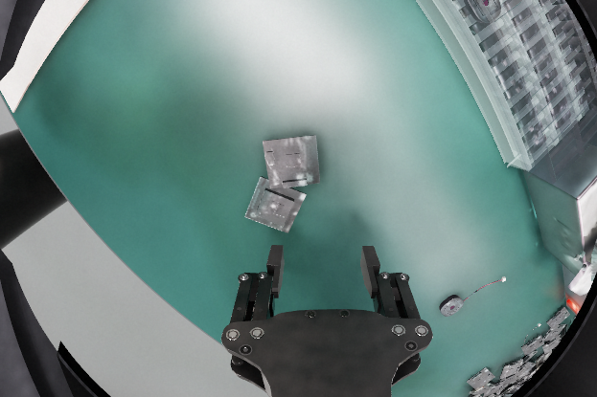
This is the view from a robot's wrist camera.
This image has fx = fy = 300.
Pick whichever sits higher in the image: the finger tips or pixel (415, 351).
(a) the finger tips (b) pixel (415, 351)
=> (a)
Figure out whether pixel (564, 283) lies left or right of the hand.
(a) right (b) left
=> (a)
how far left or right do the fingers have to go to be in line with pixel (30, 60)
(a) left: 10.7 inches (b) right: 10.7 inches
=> (a)
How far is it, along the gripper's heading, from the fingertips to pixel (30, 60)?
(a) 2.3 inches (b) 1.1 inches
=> (a)
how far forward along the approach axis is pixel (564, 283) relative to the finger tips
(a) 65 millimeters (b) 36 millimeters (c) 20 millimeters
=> (a)
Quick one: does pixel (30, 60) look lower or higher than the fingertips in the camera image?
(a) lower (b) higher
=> (b)
